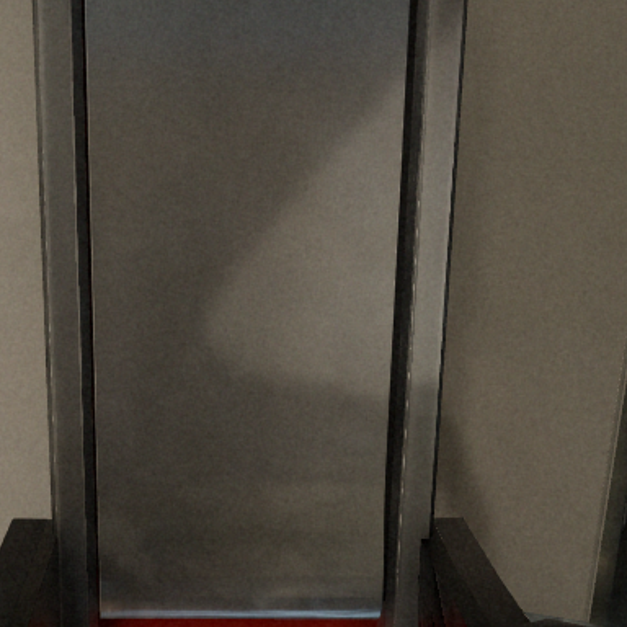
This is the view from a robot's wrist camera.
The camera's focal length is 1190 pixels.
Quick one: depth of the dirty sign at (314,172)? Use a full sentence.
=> The z-distance from the camera to the dirty sign at (314,172) is 14.2 cm.
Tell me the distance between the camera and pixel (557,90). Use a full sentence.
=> In this image, the depth of pixel (557,90) is roughly 20.9 cm.
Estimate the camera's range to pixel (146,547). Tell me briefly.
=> The camera's distance to pixel (146,547) comes out to 14.9 cm.
